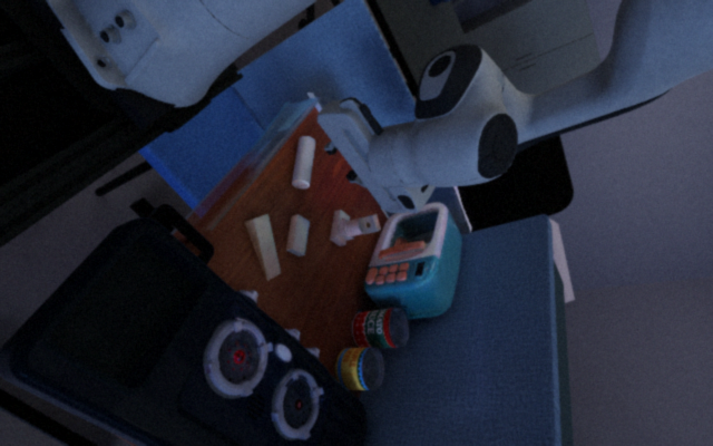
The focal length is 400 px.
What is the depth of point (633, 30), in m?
0.347
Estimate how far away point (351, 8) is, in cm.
79.3
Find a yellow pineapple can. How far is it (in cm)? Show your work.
Pixel: (367, 376)
Edges: (334, 368), (384, 368)
Apparent span = 384 - 334 = 50 px
Actual span ~ 8.6 cm
Depth = focal length * actual span / apparent span = 400 * 8.6 / 50 = 68.8 cm
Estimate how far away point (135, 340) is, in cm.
40.7
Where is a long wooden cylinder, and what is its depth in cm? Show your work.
Pixel: (308, 156)
Edges: (300, 188), (307, 136)
Apparent span = sqrt((307 - 300)**2 + (188 - 136)**2) = 52 px
Actual span ~ 9.3 cm
Depth = focal length * actual span / apparent span = 400 * 9.3 / 52 = 71.5 cm
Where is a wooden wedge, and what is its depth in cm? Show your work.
Pixel: (263, 238)
Edges: (255, 217), (277, 275)
Apparent span = sqrt((277 - 255)**2 + (275 - 217)**2) = 62 px
Actual span ~ 9.5 cm
Depth = focal length * actual span / apparent span = 400 * 9.5 / 62 = 61.3 cm
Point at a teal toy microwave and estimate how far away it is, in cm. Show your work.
Pixel: (419, 252)
Edges: (376, 245), (458, 272)
Apparent span = sqrt((458 - 376)**2 + (272 - 245)**2) = 86 px
Actual span ~ 17.1 cm
Depth = focal length * actual span / apparent span = 400 * 17.1 / 86 = 79.5 cm
